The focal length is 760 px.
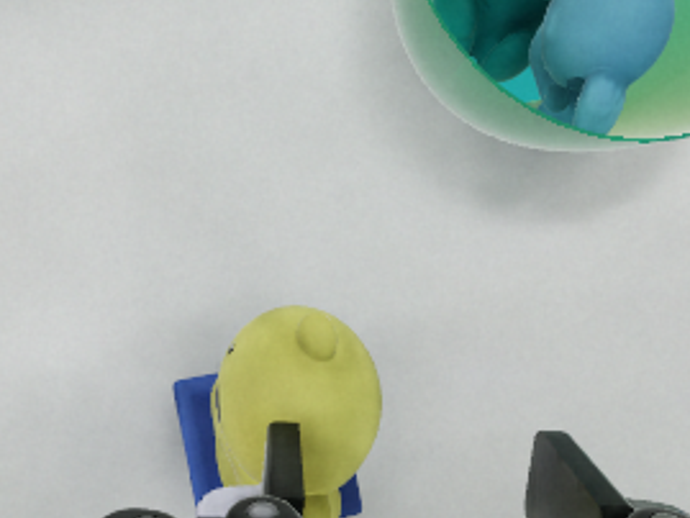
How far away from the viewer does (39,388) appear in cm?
27.6

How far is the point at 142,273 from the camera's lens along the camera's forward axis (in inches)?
11.49

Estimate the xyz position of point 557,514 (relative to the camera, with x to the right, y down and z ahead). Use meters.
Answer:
(0.042, 0.052, 0.152)

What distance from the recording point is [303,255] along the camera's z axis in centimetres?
30.8

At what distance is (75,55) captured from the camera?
0.300 metres

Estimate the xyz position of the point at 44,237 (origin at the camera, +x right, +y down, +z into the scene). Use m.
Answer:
(-0.115, -0.008, 0.286)

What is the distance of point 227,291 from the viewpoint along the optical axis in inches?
11.75

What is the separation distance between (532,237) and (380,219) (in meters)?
0.065

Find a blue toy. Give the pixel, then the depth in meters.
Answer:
(629, 26), 0.254 meters

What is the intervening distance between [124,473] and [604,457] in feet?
0.649

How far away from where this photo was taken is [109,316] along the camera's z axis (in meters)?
0.286

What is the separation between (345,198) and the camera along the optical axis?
12.43 inches

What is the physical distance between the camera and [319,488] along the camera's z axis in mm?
173

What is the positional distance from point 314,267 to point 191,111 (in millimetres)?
78
